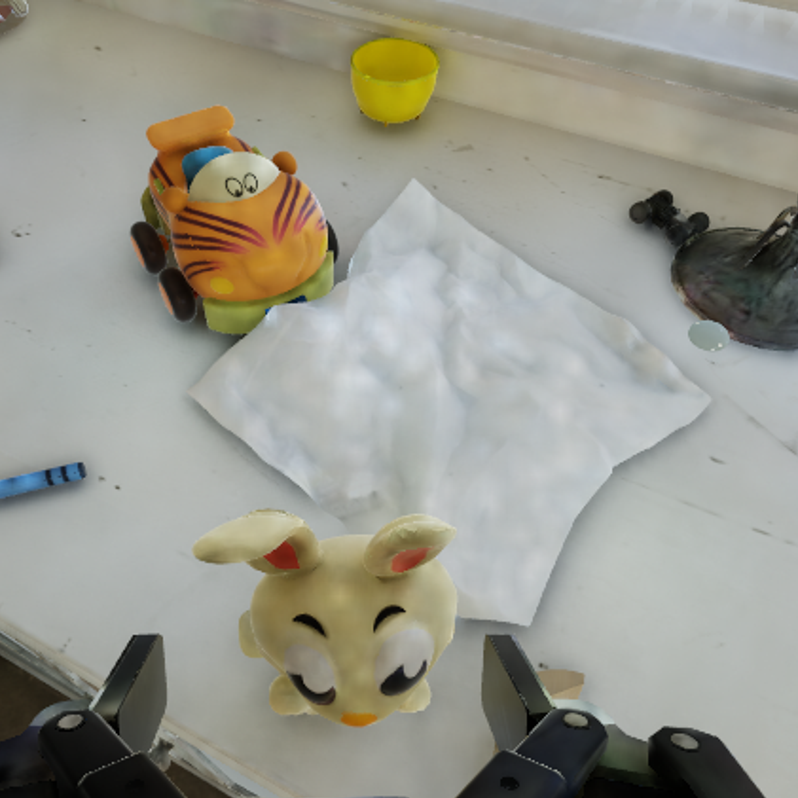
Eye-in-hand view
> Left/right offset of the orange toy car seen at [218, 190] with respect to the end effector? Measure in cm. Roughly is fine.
5 cm left.
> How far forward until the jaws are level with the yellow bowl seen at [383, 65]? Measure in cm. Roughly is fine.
About 33 cm.
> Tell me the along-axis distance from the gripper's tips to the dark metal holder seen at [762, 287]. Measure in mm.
About 179 mm.
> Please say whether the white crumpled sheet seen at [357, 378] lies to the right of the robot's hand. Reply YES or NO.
YES.
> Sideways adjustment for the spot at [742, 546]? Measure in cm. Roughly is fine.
18 cm right.
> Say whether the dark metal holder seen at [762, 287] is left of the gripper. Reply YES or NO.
NO.
